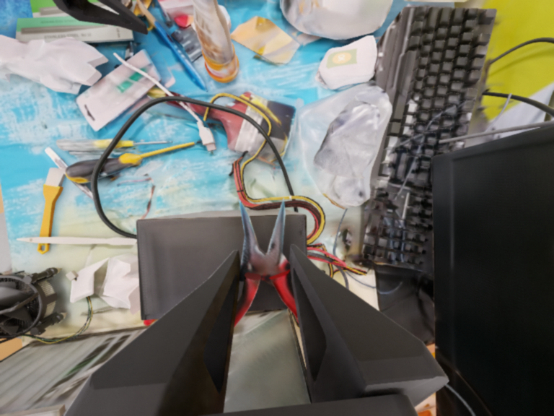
Where does the crumpled white sheet at column 122, row 279 sit, left or right, with respect to the gripper?

left

How do I reposition the tool tip sideways and up or down so it's aimed at the clear plastic bag at column 341, row 144? In cm, please. Leave out the unit. Count right and down as positive.

(9.0, -5.3)

For alignment with the yellow brush at column 54, row 183, is a rightward move of the end effector required?

no

Give the sideways, vertical and forward/back distances from the fingertips to the wide paintbrush at column 280, row 116. In cm, please. Leave out the unit. Count right and down and forward as positive.

(3.3, -7.9, 24.6)

What's the along-axis gap between the gripper tips and the yellow brush at column 54, row 183? In cm, please. Leave out the unit.

19.5

